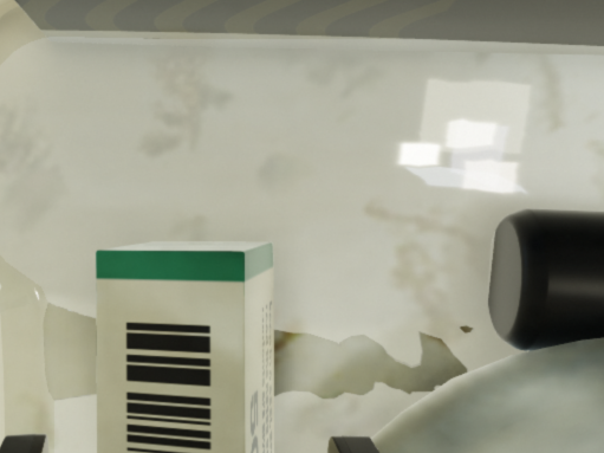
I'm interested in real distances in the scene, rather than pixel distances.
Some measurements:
distance between pixel column 598, row 292 and pixel column 235, row 337	7 centimeters
pixel column 62, row 341-pixel column 513, row 432 closer to camera	pixel column 513, row 432
lens-to-pixel column 357, row 342 distance	19 centimeters
pixel column 134, row 250 depth from viewpoint	15 centimeters
depth at pixel column 235, row 337	15 centimeters
camera range to pixel column 598, row 292	17 centimeters
pixel column 513, row 416 camera depth	16 centimeters
